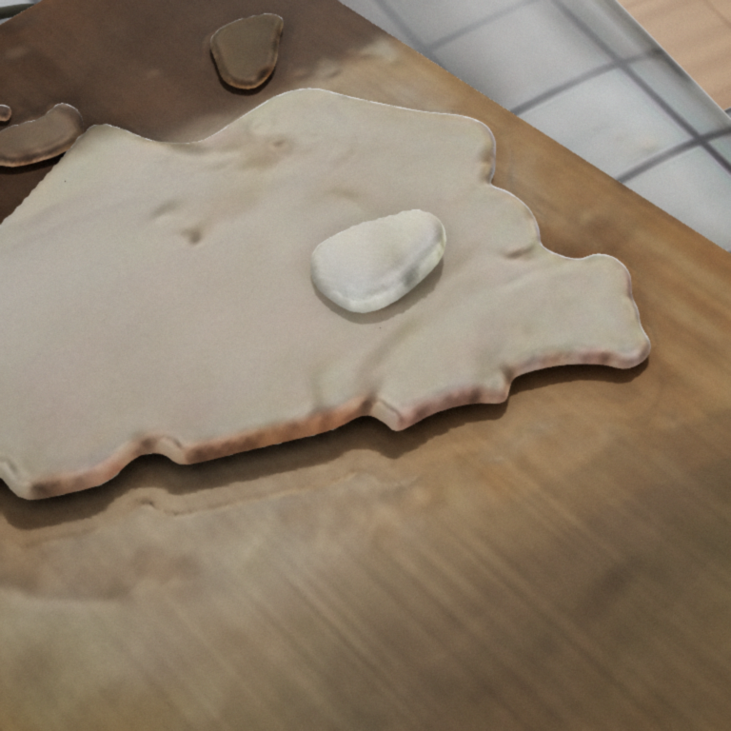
Query: How far is the white dough sheet at (183, 354) from where the picture was taken? Answer in a sentence.
Result: The range from the camera to the white dough sheet at (183, 354) is 215 millimetres.
Query: Which one's further back, the spot at pixel (227, 719) or the small white dough scrap at (381, 276)? Answer in a sentence.
Result: Seen from the camera, of the spot at pixel (227, 719) and the small white dough scrap at (381, 276) the further one is the small white dough scrap at (381, 276).
Query: So is the spot at pixel (75, 151) further from the camera than 200 millimetres, would you say?
Result: Yes
Query: For this image, is the spot at pixel (477, 119) less than 100 millimetres away from the camera?
Result: No
Query: Not the pixel distance, the real one: how far is the white dough sheet at (183, 354) from the small white dough scrap at (381, 276)? Answer in a sentence.
Result: The real-world distance between the white dough sheet at (183, 354) and the small white dough scrap at (381, 276) is approximately 49 millimetres.
Query: What's the straight distance from the spot at pixel (566, 155) over to the spot at pixel (477, 119)? Answer in a sentence.
Result: The distance of the spot at pixel (566, 155) from the spot at pixel (477, 119) is about 27 millimetres.
Query: What is the depth value of the spot at pixel (181, 95)? Answer in a sentence.
Result: The distance between the lens and the spot at pixel (181, 95) is 267 millimetres.
Query: In this picture, how far from the camera is the spot at pixel (624, 266)? Answer in a sentence.
Result: From the look of it, the spot at pixel (624, 266) is 229 millimetres from the camera.
